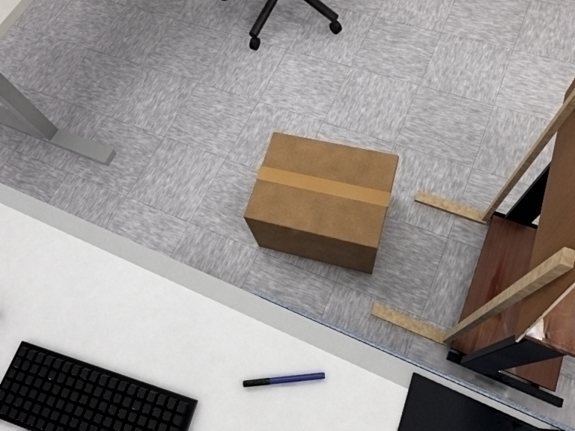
- how far is the carton located at (314,205) from the pen located at (248,383) in real life
A rough figure will do.
- Approximately 0.7 metres.
- By what amount is the surface at (266,22) deeper than the carton located at (314,205)? A rough figure will do.
- Approximately 0.7 metres.
- What distance is there between the surface at (409,248) and the surface at (274,285)? A rough figure will do.
- Approximately 0.5 metres.
- What's the camera's distance to the pen located at (248,383)? A rough figure will do.
- Approximately 0.8 metres.
- Tell me the distance from the viewpoint to the surface at (409,248). A rough figure will do.
- Approximately 1.6 metres.
- Which is farther out, the surface at (235,71) or the surface at (274,285)?
- The surface at (235,71).
- farther from camera: the surface at (472,218) than the surface at (185,62)? True or false?
- False.
